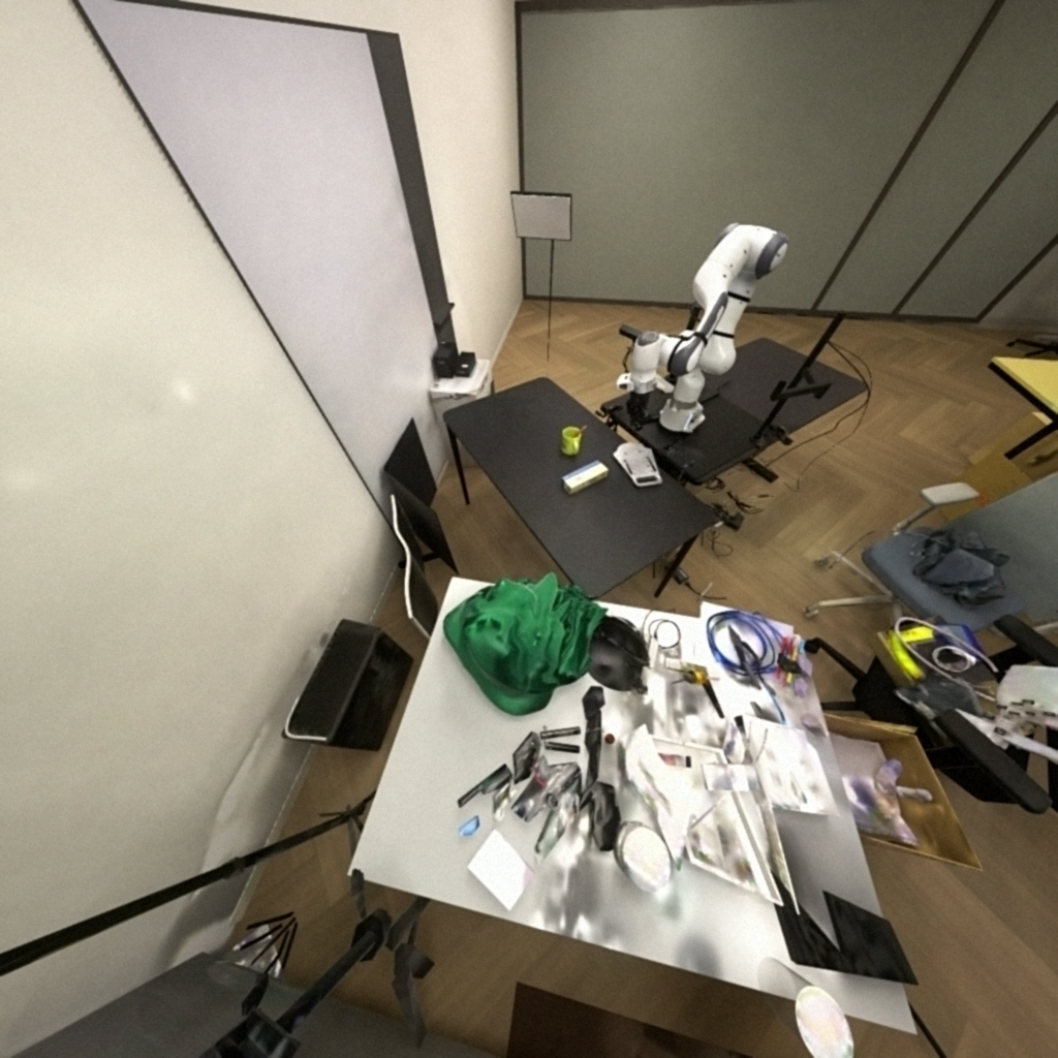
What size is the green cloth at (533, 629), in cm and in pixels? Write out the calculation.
Actual size: about 43.8 cm
Edge pixels: (474, 678), (581, 590)
Size in the image = sqrt((581 - 474)^2 + (678 - 590)^2) = 139 px
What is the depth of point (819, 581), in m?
2.030
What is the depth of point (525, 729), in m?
0.951
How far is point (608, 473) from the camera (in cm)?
151.7
